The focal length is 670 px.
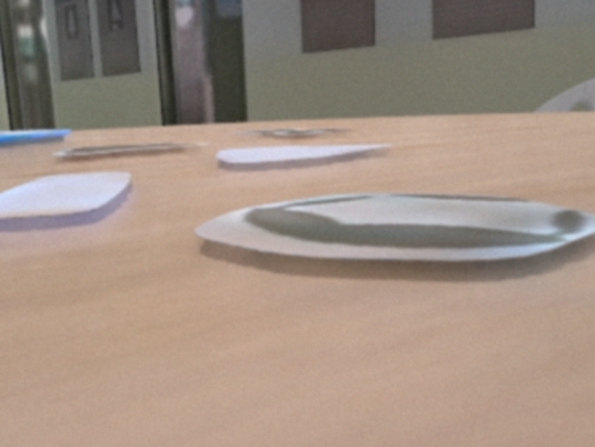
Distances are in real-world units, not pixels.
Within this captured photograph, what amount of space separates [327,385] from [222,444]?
0.010 metres

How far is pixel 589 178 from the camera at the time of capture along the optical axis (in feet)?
0.490

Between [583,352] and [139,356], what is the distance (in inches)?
1.35

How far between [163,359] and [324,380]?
0.013m

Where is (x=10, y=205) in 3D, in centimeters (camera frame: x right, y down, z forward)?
(-5.5, -0.3, 12.6)

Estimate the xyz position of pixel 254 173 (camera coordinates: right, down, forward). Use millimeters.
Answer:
(-12, -14, 188)

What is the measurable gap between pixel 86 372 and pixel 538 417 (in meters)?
0.032

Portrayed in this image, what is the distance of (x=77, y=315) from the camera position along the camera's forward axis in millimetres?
65

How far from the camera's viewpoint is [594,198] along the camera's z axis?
0.400 ft

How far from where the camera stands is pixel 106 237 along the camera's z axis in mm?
104

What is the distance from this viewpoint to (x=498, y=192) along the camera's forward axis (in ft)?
0.440

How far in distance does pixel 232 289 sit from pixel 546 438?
0.039 meters

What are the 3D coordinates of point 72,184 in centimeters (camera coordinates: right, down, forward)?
(-5.3, -0.9, 15.7)

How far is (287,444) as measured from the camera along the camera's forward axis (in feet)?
0.129

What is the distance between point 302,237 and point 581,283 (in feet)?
0.107

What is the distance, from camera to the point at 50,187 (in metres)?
0.152

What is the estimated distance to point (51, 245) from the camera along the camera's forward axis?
0.099m

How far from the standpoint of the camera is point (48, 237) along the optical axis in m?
0.106
